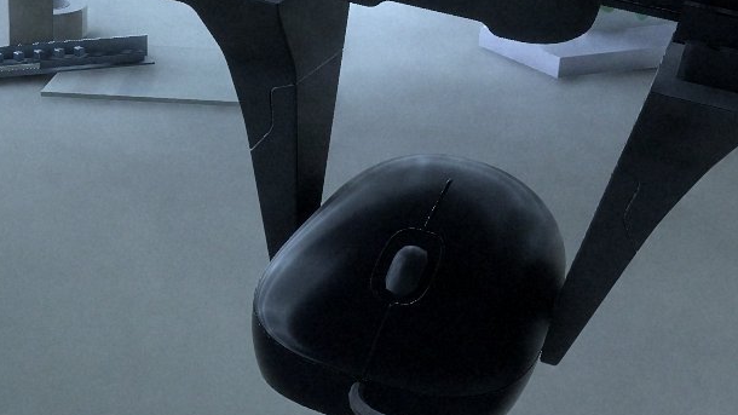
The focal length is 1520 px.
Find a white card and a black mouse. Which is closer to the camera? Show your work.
White card: pixel (209, 84), depth ≈ 83.9 cm
Black mouse: pixel (356, 293), depth ≈ 30.3 cm
Depths: 30.3 < 83.9
Answer: black mouse
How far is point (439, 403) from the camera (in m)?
0.290
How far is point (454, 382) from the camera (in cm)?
29.0
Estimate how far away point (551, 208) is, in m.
0.680
